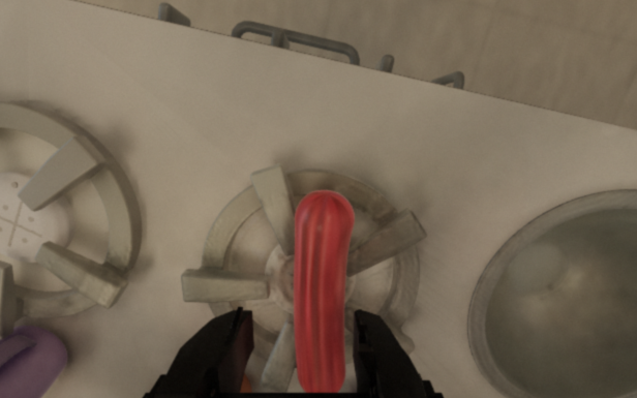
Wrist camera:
The 3D distance between the red hot dog at pixel (320, 370) and pixel (183, 73) comes to 6.6 inches.
The red hot dog at pixel (320, 370) is at a depth of 6.1 inches.
In camera coordinates, pixel (381, 136) has a depth of 6.7 inches.
